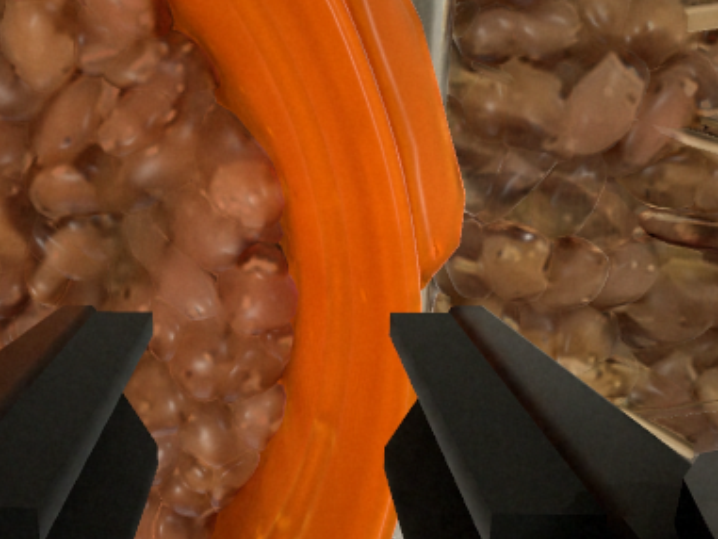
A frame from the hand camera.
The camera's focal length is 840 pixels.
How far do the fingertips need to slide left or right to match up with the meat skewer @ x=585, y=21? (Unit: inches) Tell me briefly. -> Approximately 4 in to the right.
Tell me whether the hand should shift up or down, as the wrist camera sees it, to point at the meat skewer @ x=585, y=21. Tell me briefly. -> It has to go up to point at the meat skewer @ x=585, y=21.
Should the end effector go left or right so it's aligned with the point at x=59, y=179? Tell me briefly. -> For the point at x=59, y=179, it's left.
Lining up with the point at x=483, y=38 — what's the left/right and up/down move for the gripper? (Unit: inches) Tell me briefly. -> I'd say 3 in to the right and 2 in up.
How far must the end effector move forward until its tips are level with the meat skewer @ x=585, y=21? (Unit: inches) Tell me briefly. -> Approx. 8 in.
